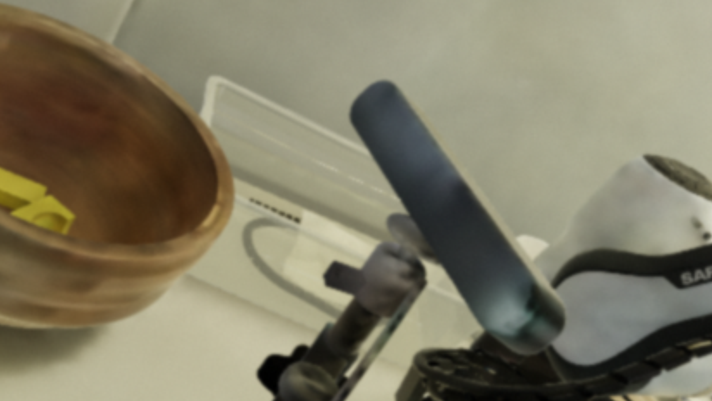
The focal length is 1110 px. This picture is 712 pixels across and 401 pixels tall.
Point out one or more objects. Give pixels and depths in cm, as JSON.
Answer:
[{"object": "round wooden bowl", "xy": [175, 203], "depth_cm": 95.1}]

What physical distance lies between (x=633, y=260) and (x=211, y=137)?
1.282ft

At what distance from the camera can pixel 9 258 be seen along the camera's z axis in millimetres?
741

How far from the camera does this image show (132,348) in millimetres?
926

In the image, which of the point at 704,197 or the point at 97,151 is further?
the point at 97,151

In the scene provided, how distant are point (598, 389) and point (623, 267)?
0.370 feet

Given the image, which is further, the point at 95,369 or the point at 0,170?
the point at 0,170

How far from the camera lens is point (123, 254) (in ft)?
2.525

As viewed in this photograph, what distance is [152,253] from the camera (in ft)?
2.589

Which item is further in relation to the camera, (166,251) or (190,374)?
(190,374)

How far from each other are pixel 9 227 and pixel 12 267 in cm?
3.3

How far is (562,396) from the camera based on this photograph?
0.648 meters

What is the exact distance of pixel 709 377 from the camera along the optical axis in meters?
0.773

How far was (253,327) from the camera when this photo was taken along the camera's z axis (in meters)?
1.036

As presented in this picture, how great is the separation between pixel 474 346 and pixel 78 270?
347mm

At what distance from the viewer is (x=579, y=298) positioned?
2.419ft

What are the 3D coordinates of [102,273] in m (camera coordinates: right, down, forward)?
(-0.176, 0.051, 0.768)

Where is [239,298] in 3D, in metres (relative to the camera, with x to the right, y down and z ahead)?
(-0.112, 0.093, 1.059)
